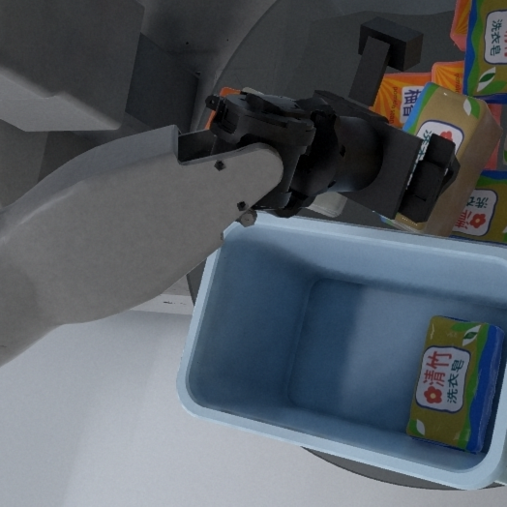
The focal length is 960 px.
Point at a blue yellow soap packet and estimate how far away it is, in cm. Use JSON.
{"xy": [458, 395], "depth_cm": 84.3}
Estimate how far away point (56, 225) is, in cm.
59.5
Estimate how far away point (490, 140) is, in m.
0.881
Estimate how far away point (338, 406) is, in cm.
92.1
